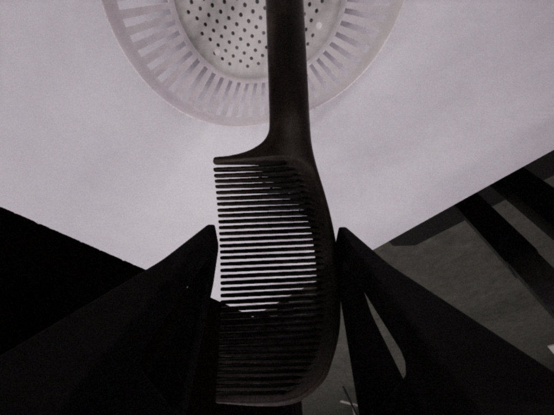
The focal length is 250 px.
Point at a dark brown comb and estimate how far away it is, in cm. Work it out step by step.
Location: (289, 155)
Opposite edges: (217, 203), (327, 202)
Size in the image = sqrt((327 - 217)^2 + (203 - 202)^2) = 110 px
Actual size ≈ 4.9 cm
Depth = focal length * actual size / size in the image = 250 * 4.9 / 110 = 11.1 cm
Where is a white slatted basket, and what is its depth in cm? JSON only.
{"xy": [244, 75], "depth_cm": 21.5}
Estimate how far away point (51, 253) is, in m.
0.955
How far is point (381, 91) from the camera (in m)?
0.230
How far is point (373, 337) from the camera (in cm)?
8.9
